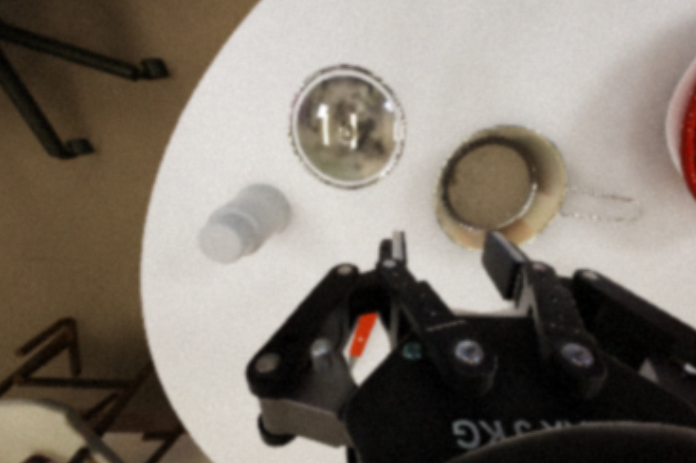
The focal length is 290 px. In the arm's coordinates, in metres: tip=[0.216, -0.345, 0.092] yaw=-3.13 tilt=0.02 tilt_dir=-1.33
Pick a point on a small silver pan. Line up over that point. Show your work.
Small silver pan: at (497, 192)
Going straight down, the gripper lands at: (426, 203)
Offset right in the picture ≈ 0.059 m
Offset up in the picture ≈ 0.011 m
Picture right, in the arm's axes = (cos(yaw), sin(yaw)) = (cos(-3.13), sin(-3.13)) = (-1.000, -0.012)
Picture up, in the arm's axes = (-sin(yaw), cos(yaw)) = (0.012, -1.000)
Move = offset right × picture right + offset up × picture up = 0.059 × (-1.000, -0.012) + 0.011 × (0.012, -1.000) = (-0.059, -0.012) m
Target = tip + move = (0.216, -0.345) + (-0.059, -0.012) = (0.157, -0.357) m
Length of the move = √((-0.059)² + (-0.012)²) = 0.060 m
Lined up before the move (within 0.02 m)? 0.060 ≥ 0.02, so no
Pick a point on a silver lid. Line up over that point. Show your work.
Silver lid: at (332, 139)
Going straight down, the gripper lands at: (426, 203)
Offset right in the picture ≈ -0.076 m
Offset up in the picture ≈ 0.050 m
Picture right, in the arm's axes = (cos(yaw), sin(yaw)) = (cos(-3.13), sin(-3.13)) = (-1.000, -0.012)
Picture up, in the arm's axes = (-sin(yaw), cos(yaw)) = (0.012, -1.000)
Move = offset right × picture right + offset up × picture up = -0.076 × (-1.000, -0.012) + 0.050 × (0.012, -1.000) = (0.077, -0.049) m
Target = tip + move = (0.216, -0.345) + (0.077, -0.049) = (0.293, -0.394) m
Length of the move = √(0.077² + (-0.049)²) = 0.091 m
Lined up before the move (within 0.02 m)? 0.091 ≥ 0.02, so no
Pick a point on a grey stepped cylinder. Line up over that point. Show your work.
Grey stepped cylinder: at (243, 234)
Going straight down, the gripper lands at: (426, 203)
Offset right in the picture ≈ -0.126 m
Offset up in the picture ≈ -0.005 m
Picture right, in the arm's axes = (cos(yaw), sin(yaw)) = (cos(-3.13), sin(-3.13)) = (-1.000, -0.012)
Picture up, in the arm's axes = (-sin(yaw), cos(yaw)) = (0.012, -1.000)
Move = offset right × picture right + offset up × picture up = -0.126 × (-1.000, -0.012) + (-0.005) × (0.012, -1.000) = (0.126, 0.007) m
Target = tip + move = (0.216, -0.345) + (0.126, 0.007) = (0.342, -0.338) m
Length of the move = √(0.126² + 0.007²) = 0.126 m
Lined up before the move (within 0.02 m)? 0.126 ≥ 0.02, so no
